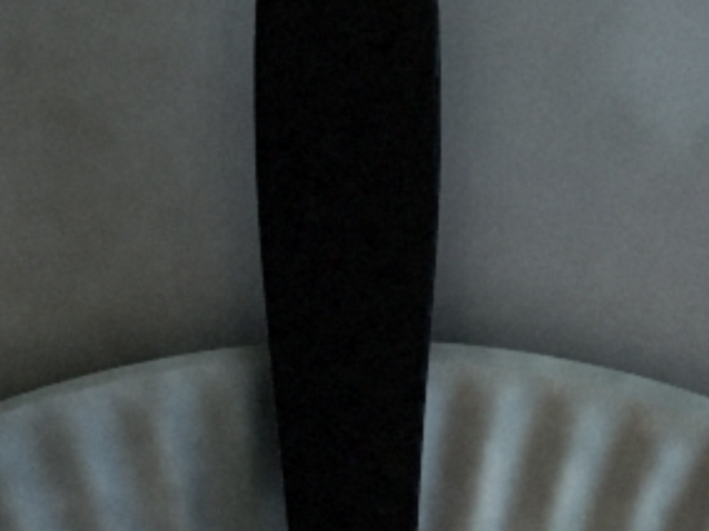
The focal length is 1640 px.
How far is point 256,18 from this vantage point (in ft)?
0.56

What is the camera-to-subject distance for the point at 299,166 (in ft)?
0.56

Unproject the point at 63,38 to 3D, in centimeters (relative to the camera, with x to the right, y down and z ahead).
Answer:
(-3.5, -2.7, 19.9)

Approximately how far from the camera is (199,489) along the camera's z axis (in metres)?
0.18

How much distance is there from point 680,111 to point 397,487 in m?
0.06

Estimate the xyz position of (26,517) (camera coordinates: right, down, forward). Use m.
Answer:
(-0.035, 0.027, 0.175)

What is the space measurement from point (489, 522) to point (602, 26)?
6.3 centimetres

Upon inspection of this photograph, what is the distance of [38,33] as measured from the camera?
0.652 ft

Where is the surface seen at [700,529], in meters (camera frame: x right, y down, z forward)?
(0.037, 0.028, 0.177)

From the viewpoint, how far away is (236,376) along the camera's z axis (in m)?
0.17

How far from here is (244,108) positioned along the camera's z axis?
0.20 meters

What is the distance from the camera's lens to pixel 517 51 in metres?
0.20

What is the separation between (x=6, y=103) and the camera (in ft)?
0.65

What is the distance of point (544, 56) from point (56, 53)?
59 mm

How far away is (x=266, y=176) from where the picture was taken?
0.562 ft
